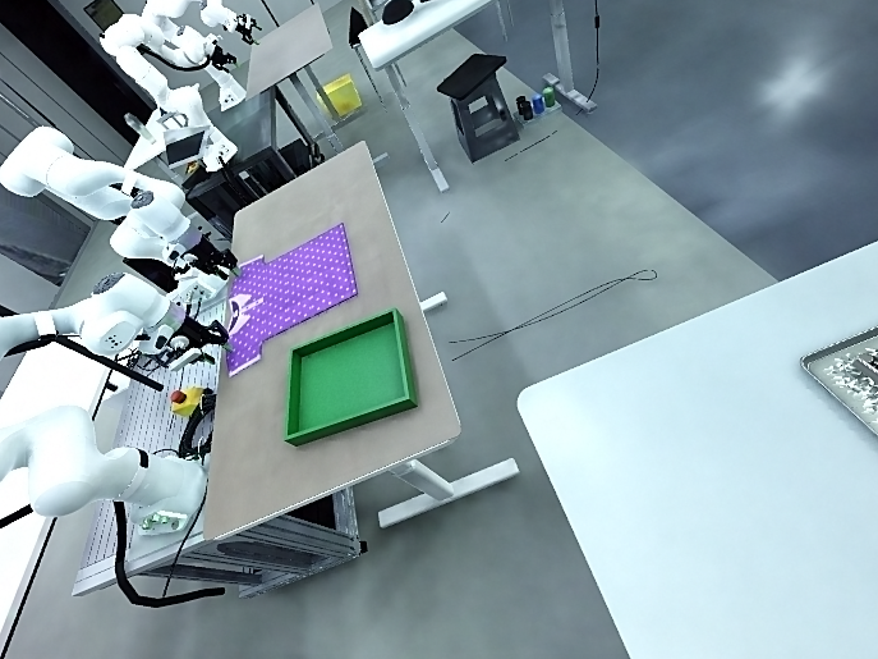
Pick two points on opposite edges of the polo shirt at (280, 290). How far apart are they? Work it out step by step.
True size ≈ 43.6 cm
Opposite edges: (229, 326), (348, 245)
Size in pixels = √((348 − 229)² + (326 − 245)²) = 144 px
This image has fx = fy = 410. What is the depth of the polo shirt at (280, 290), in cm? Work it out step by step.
Distance from the camera = focal length × true size ÷ size in pixels = 410 × 43.6 ÷ 144 = 124.1 cm
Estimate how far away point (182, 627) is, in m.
1.673
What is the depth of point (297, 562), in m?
1.416
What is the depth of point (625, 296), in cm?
169.4
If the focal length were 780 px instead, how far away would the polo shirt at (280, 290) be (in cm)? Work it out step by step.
Distance from the camera = focal length × true size ÷ size in pixels = 780 × 43.6 ÷ 144 = 236.2 cm
